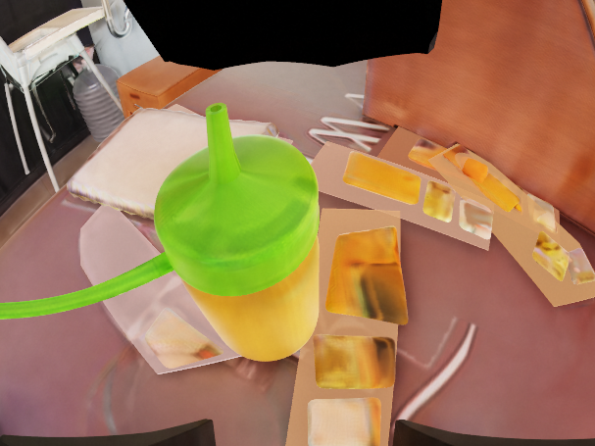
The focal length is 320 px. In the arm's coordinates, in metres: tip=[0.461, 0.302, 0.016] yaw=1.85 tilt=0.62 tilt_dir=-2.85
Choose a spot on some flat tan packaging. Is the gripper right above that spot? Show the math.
Flat tan packaging: pixel (403, 143)
Where the gripper would land: (305, 441)
Error right in the picture ~ 0.092 m
Error up in the picture ~ 0.241 m
Picture right, in the arm's axes = (cos(yaw), sin(yaw)) = (cos(1.85), sin(1.85)) = (-0.276, 0.961)
Picture up, in the arm's axes = (-sin(yaw), cos(yaw)) = (-0.961, -0.276)
Move = error right * picture right + error up * picture up = 0.092 * (-0.276, 0.961) + 0.241 * (-0.961, -0.276) = (-0.257, 0.022) m
New position = tip + move = (0.461, 0.302) + (-0.257, 0.022) = (0.204, 0.324) m
Distance to move = sqrt((-0.257)**2 + 0.022**2) = 0.258 m
Lined up (within 0.02 m)? 0.258 >= 0.02, so no
